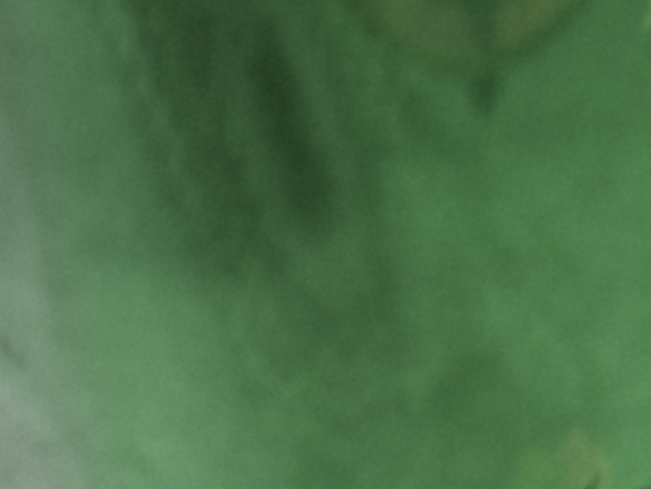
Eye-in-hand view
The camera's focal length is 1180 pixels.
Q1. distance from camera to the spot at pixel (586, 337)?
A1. 12.2 centimetres

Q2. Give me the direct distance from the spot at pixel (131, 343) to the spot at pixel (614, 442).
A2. 5.8 centimetres

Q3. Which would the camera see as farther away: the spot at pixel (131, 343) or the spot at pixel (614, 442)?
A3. The spot at pixel (614, 442)

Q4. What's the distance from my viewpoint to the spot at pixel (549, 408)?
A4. 12.7 centimetres

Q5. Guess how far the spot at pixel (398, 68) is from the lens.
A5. 10.1 centimetres

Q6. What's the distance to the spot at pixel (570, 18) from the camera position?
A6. 9.9 centimetres

